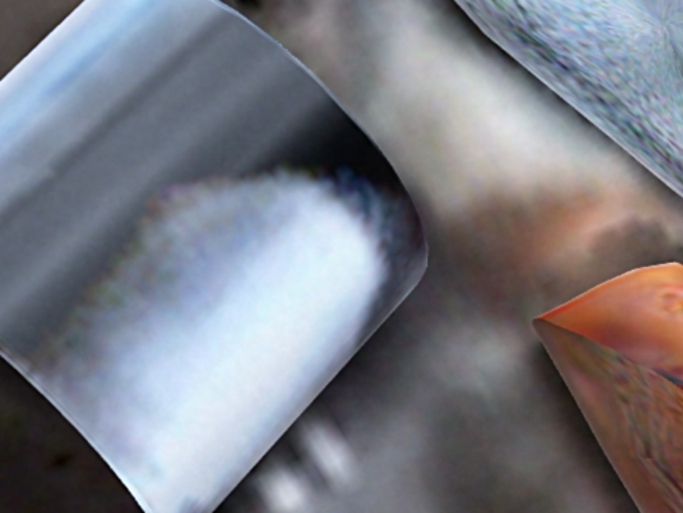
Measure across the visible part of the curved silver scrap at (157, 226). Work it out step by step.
Physical size ≈ 4.4 cm
Edges: (23, 376), (304, 64)
Apparent size = sqrt((304 - 23)^2 + (376 - 64)^2) = 420 px
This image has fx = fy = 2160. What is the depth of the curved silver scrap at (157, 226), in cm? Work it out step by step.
Distance = focal length * physical size / apparent size = 2160 * 4.4 / 420 = 22.6 cm
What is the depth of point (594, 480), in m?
0.260
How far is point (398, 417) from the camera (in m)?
0.253
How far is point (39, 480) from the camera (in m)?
0.253
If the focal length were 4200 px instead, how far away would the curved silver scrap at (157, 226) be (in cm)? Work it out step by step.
Distance = focal length * physical size / apparent size = 4200 * 4.4 / 420 = 44.0 cm
